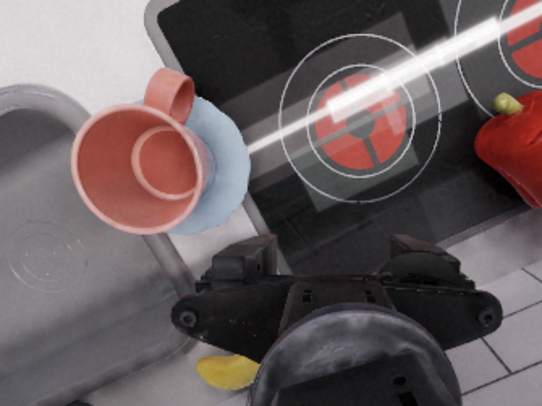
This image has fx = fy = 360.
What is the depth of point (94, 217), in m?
0.28
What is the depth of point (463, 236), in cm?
22.3
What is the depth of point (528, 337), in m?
0.18
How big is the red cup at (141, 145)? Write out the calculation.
Real size: about 5.5 cm
Endpoints: (113, 105), (189, 213)
Size in the image = sqrt((189 - 113)^2 + (213 - 105)^2) = 132 px
